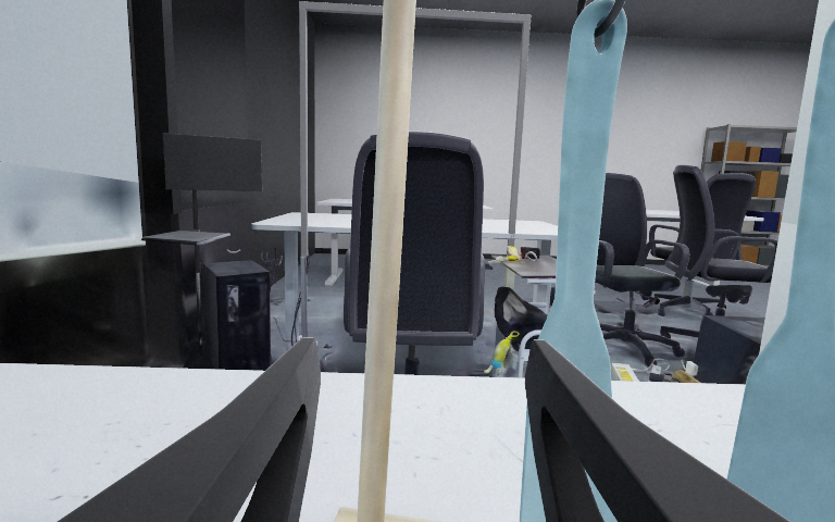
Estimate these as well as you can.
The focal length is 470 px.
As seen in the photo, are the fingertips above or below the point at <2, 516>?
Above.
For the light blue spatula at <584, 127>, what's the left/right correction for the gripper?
69 mm right.
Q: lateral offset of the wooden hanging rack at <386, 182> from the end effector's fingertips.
17 mm left.
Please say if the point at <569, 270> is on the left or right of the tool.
Right.
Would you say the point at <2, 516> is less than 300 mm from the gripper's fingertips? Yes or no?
No.
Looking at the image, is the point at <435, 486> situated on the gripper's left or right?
Right.
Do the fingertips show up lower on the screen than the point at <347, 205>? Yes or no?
Yes.
